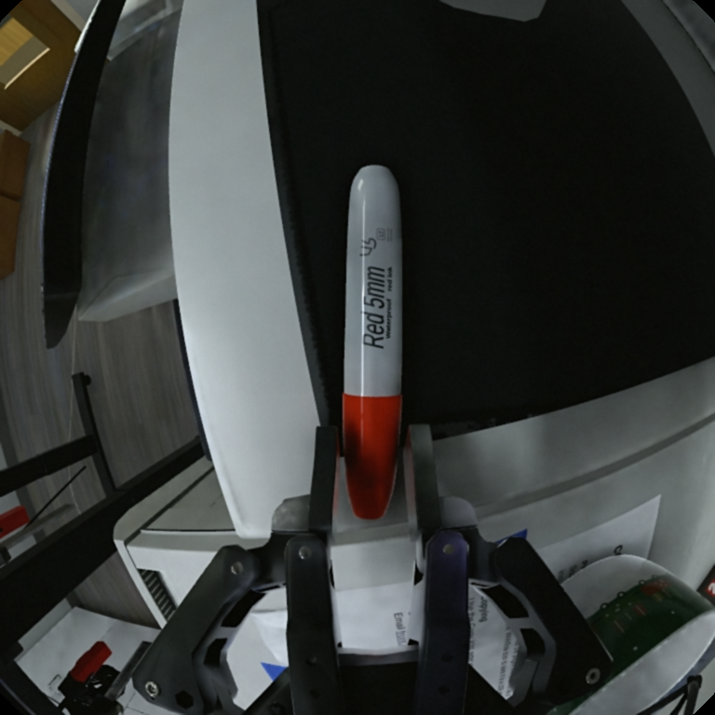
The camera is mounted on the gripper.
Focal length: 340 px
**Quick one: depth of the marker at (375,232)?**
114 mm or so.

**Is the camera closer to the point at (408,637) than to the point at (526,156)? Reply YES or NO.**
YES

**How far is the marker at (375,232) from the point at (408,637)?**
Roughly 137 mm.

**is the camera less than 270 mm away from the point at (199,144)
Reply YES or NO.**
YES

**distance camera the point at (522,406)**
Looks like 133 mm.

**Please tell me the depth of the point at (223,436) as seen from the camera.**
Around 139 mm.

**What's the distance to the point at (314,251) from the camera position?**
About 131 mm from the camera.

